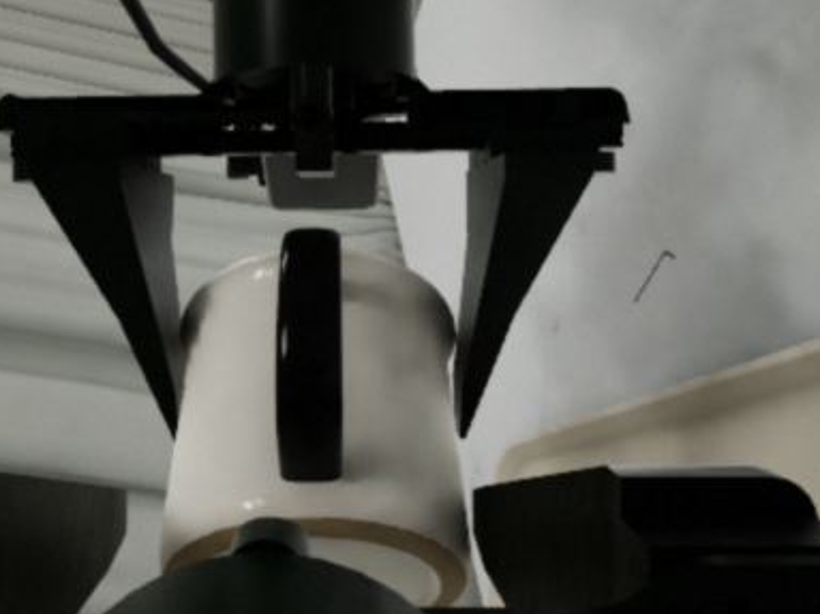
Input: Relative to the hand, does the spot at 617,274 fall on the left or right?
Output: Right.
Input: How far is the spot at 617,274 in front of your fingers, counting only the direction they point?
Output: Approx. 169 mm.
